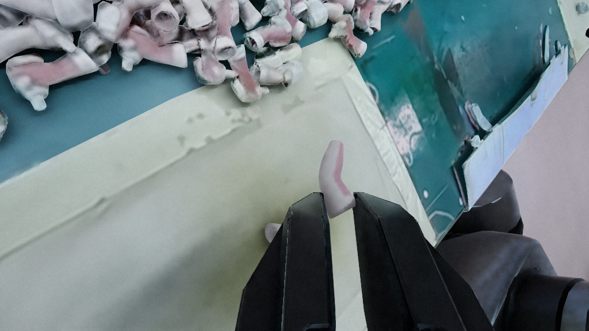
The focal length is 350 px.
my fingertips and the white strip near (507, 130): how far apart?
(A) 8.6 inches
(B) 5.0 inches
A
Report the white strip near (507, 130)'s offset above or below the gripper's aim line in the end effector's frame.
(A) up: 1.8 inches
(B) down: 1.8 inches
B
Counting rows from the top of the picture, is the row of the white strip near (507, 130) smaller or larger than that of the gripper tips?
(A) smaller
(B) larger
A
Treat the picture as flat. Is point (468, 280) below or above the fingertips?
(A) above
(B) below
B
